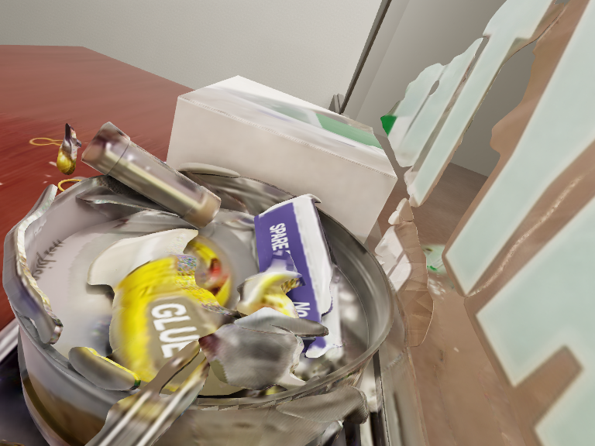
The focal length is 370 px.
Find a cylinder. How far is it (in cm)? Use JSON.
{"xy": [180, 197], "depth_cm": 24.7}
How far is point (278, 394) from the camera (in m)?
0.139
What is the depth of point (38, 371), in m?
0.143
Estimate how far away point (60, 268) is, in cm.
20.0
